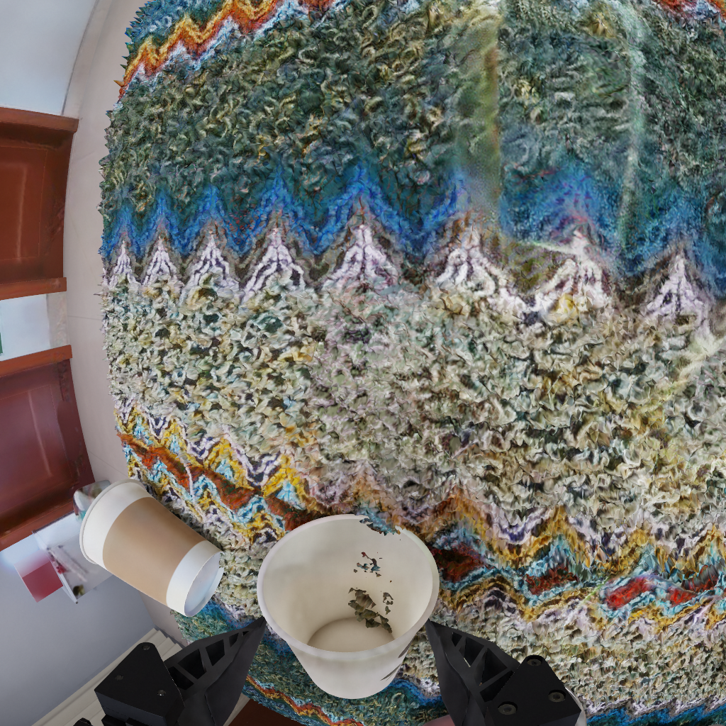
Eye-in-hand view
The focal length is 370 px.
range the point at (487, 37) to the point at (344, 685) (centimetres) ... 28
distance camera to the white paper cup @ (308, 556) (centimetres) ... 16
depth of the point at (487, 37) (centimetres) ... 10
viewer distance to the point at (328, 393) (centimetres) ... 16
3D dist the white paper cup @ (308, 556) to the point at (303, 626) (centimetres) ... 5
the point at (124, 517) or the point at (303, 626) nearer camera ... point at (303, 626)
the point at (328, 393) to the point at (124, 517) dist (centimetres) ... 16
